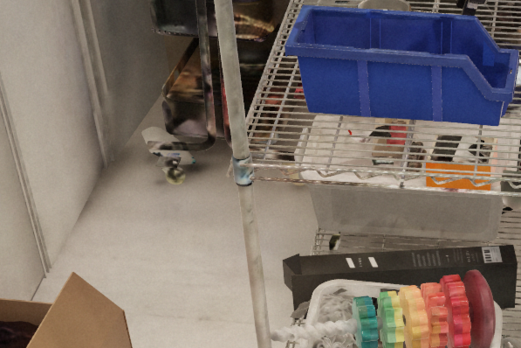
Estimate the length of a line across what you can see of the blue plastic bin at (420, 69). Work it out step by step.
True span ≈ 17.3 cm
Edge pixels: (397, 118), (404, 11)
Span in the image = sqrt((404 - 397)^2 + (118 - 11)^2) = 107 px
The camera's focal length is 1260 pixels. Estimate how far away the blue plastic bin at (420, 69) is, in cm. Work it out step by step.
Distance = focal length * true span / span in the image = 1260 * 17.3 / 107 = 203.7 cm
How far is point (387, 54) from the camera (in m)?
1.960
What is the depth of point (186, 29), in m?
2.959
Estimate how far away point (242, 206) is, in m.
2.031
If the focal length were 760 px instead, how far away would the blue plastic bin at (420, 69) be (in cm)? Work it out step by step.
Distance = focal length * true span / span in the image = 760 * 17.3 / 107 = 122.9 cm
